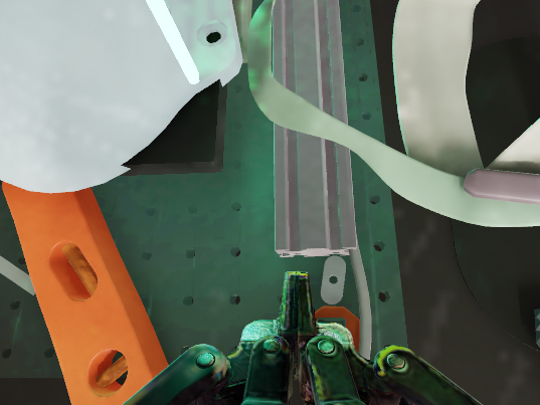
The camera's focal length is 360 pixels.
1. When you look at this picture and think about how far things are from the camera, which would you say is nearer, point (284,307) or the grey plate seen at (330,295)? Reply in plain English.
Measured from the camera, the closer of point (284,307) and the grey plate seen at (330,295) is point (284,307).
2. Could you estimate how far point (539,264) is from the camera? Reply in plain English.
Point (539,264) appears at a camera distance of 18.2 centimeters.
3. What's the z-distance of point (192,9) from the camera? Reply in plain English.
In this image, the depth of point (192,9) is roughly 19.9 centimeters.
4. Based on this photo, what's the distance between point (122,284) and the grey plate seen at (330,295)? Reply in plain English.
The actual distance between point (122,284) and the grey plate seen at (330,295) is close to 10.7 centimeters.
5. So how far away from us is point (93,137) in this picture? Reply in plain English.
Along the camera's viewing axis, point (93,137) is 16.4 centimeters out.
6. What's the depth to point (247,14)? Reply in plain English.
In this image, the depth of point (247,14) is roughly 22.8 centimeters.
